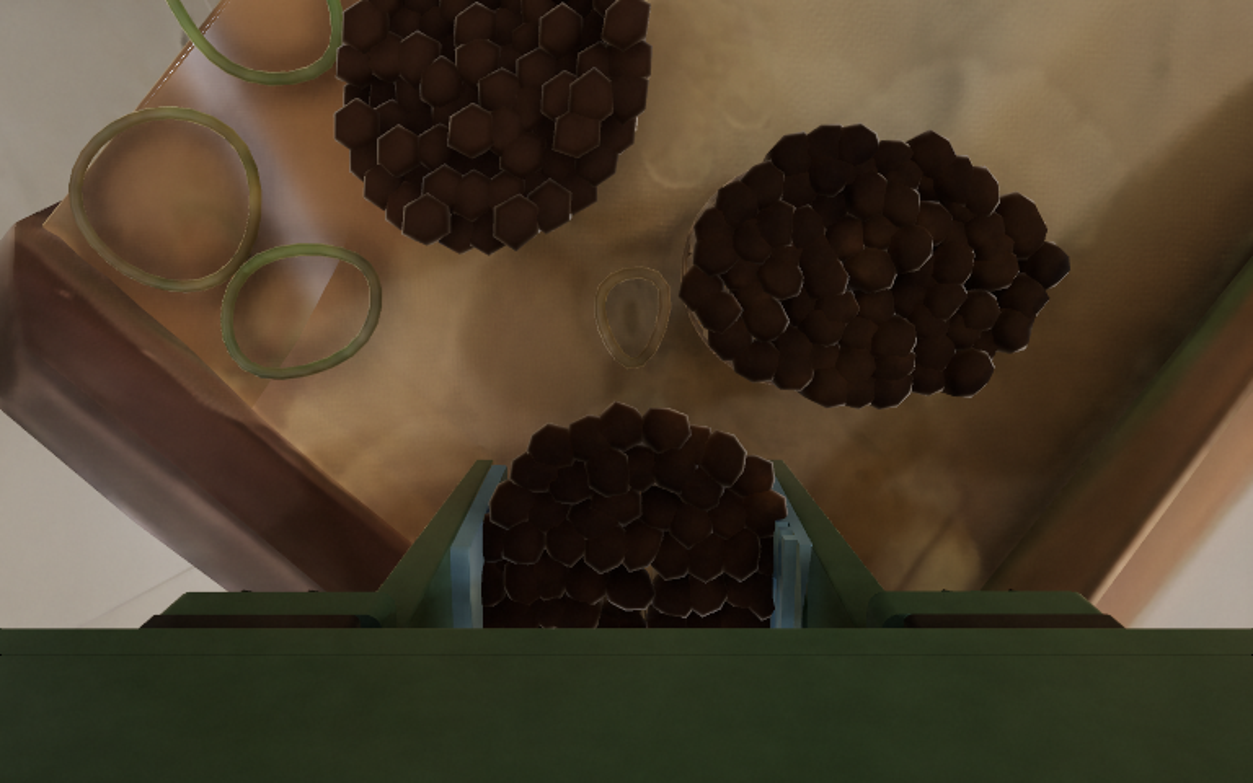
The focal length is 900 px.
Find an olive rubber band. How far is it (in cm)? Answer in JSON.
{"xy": [180, 116], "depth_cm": 20.1}
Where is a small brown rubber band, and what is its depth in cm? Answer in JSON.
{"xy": [648, 353], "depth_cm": 21.2}
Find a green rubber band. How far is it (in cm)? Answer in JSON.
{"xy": [253, 77], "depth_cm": 19.9}
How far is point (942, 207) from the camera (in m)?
0.155
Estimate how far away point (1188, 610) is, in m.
0.199
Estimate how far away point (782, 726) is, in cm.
7.5
